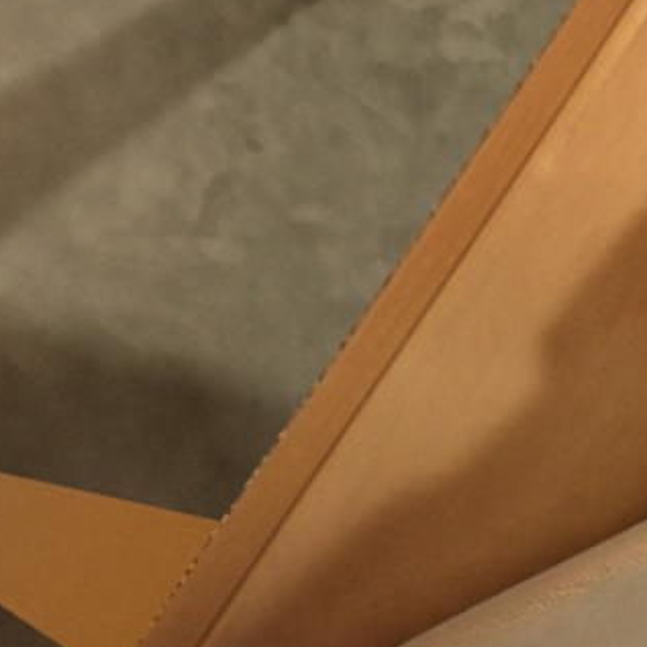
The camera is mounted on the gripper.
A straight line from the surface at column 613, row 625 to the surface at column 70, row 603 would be 0.212 m long.
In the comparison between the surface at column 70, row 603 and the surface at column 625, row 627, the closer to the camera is the surface at column 625, row 627.
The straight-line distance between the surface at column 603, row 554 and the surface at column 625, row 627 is 0.014 m.
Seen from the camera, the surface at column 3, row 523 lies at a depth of 0.480 m.
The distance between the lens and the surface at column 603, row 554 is 0.183 m.
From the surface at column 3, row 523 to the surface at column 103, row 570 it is 0.138 m.
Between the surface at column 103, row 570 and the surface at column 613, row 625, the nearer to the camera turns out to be the surface at column 613, row 625.
